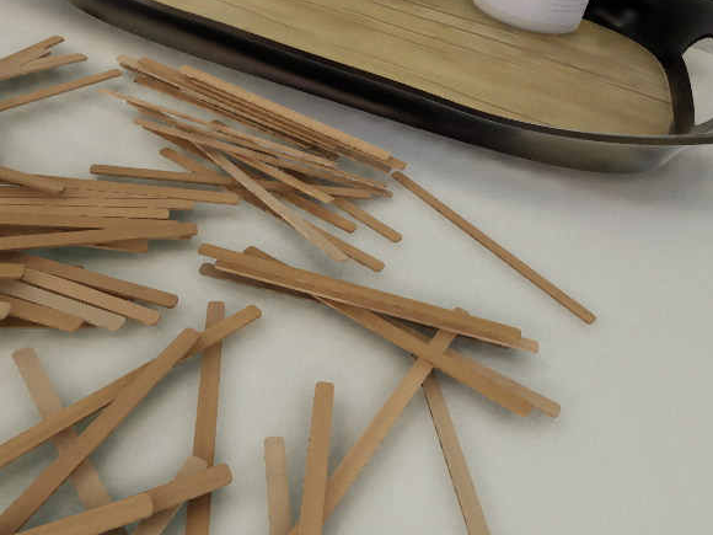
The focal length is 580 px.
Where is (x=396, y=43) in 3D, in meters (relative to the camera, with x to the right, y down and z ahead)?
(0.026, -0.138, 0.370)

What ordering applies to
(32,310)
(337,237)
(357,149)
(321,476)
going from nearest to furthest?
(321,476) → (32,310) → (337,237) → (357,149)

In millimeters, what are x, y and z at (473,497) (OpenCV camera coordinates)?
(31, 61, 148)

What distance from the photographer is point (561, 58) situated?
15.64 inches

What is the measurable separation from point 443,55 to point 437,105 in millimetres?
105

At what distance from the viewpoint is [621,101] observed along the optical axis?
359mm

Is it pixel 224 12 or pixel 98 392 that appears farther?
pixel 224 12

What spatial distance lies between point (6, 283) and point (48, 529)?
0.274 feet

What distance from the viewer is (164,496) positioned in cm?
13.1

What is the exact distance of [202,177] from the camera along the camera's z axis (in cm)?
23.4

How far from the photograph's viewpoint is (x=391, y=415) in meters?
0.16

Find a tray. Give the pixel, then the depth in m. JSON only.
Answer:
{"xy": [363, 42], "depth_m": 0.363}

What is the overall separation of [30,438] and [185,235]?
0.274 ft

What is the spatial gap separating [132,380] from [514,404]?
0.352 ft

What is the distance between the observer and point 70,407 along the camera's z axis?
0.15 metres

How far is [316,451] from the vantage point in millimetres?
146

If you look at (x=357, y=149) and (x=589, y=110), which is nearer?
(x=357, y=149)

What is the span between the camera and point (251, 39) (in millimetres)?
294
